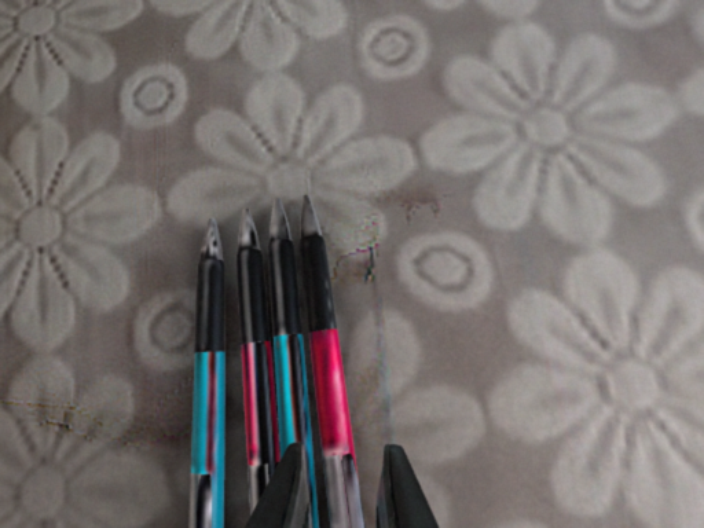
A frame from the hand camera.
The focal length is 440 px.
(1) How much extra distance from the camera does the spot at pixel [558, 28] have compared with the red pen located at [264, 451]?
Solution: around 39 mm
(2) What's the camera's distance to the teal pen located at [202, 413]?
Solution: around 143 mm
(3) Tell me how far it is between the teal pen located at [202, 413] and the red pen located at [264, 451].
Solution: around 24 mm
(4) Check whether the spot at pixel [239, 443] lies at a greater depth than the spot at pixel [662, 33].
Solution: no
(5) From where this photo was taken, how far away is the spot at pixel [110, 442]?
Solution: around 153 mm
(6) For my depth test, please say which of the spot at pixel [498, 212] and the spot at pixel [253, 425] is the farther object.
Solution: the spot at pixel [498, 212]
